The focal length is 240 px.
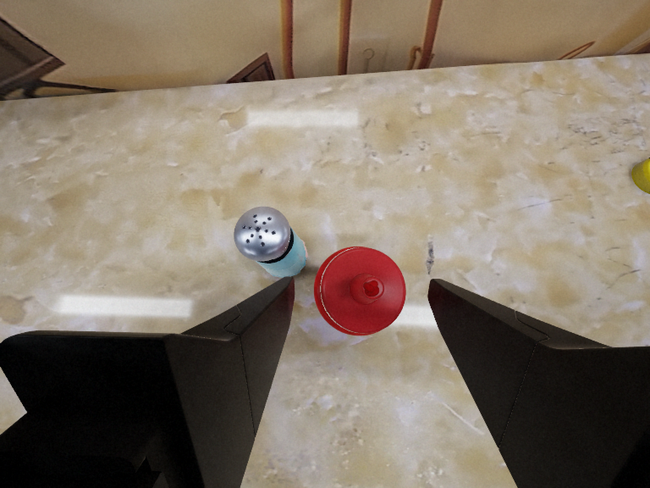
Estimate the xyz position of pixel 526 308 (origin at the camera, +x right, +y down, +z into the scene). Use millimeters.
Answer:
(188, 60, 226)

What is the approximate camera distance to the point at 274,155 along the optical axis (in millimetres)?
273

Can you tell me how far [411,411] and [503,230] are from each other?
19.2 centimetres

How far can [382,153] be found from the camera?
0.269 metres

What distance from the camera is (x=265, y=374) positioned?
0.252 feet

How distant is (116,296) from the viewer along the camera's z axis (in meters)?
0.243

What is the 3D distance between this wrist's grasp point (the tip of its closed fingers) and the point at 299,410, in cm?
16.7

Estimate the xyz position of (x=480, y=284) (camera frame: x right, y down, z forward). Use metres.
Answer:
(0.149, 0.038, 0.233)

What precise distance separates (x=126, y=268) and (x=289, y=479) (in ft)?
0.813

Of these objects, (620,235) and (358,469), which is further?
(620,235)

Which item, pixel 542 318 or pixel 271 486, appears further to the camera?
pixel 542 318

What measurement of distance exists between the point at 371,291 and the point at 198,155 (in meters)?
0.278

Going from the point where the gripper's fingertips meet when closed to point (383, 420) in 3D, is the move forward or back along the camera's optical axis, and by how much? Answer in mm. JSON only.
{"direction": "forward", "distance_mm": 99}

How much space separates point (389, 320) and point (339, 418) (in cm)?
16.0

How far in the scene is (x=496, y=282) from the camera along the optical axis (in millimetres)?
232

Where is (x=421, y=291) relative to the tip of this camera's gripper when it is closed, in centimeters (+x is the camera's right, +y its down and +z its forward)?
(7.6, 2.5, 12.2)

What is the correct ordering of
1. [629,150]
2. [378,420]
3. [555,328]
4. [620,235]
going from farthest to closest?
1. [629,150]
2. [620,235]
3. [378,420]
4. [555,328]

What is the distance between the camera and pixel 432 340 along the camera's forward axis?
22.3 cm

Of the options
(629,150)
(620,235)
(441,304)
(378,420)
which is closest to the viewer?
(441,304)

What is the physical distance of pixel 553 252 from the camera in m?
0.237

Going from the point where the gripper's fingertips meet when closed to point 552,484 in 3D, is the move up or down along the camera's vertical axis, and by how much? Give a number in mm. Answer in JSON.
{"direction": "down", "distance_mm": 33}

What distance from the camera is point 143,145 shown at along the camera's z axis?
283 mm

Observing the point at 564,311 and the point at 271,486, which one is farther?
the point at 564,311

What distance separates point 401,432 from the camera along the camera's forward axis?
0.207 meters

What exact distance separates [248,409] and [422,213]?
23.5 centimetres

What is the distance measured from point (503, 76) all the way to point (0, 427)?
623 mm

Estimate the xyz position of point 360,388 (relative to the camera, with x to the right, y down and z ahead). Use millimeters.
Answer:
(32, 128, 216)
